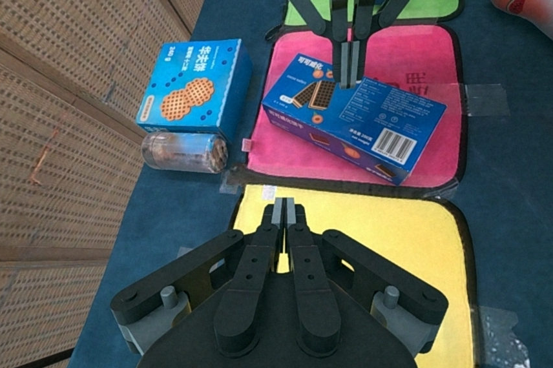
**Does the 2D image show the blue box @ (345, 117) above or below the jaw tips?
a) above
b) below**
a

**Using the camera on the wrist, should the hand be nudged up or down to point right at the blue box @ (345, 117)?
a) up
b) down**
a

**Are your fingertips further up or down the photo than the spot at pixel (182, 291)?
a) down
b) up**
b

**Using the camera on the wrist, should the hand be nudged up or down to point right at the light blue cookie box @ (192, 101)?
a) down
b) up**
b

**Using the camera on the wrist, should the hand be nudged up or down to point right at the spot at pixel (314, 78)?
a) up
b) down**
a

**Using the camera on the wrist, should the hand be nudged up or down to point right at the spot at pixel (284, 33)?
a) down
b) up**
b

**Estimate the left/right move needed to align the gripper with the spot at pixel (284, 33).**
0.6 cm to the left

